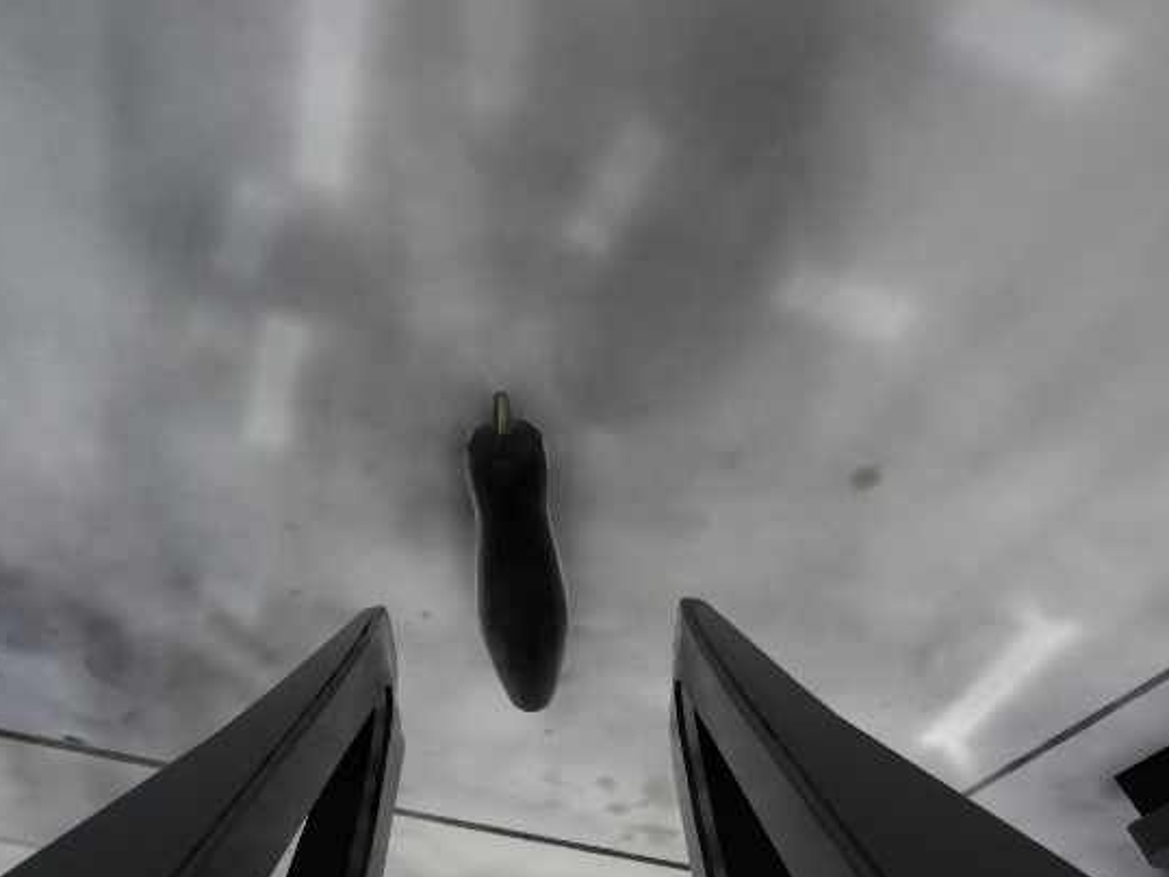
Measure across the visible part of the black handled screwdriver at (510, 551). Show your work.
Physical size: about 1.8 cm
Edge pixels: (477, 554), (557, 548)
Apparent size = sqrt((557 - 477)^2 + (554 - 548)^2) = 80 px
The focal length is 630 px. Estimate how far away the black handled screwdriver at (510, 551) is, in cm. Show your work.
Depth = focal length * physical size / apparent size = 630 * 1.8 / 80 = 14.2 cm
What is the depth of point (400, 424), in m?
0.141
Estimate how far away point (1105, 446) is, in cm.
14.3
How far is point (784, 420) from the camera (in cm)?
13.9
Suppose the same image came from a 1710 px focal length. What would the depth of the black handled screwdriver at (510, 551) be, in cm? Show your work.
Depth = focal length * physical size / apparent size = 1710 * 1.8 / 80 = 38.5 cm
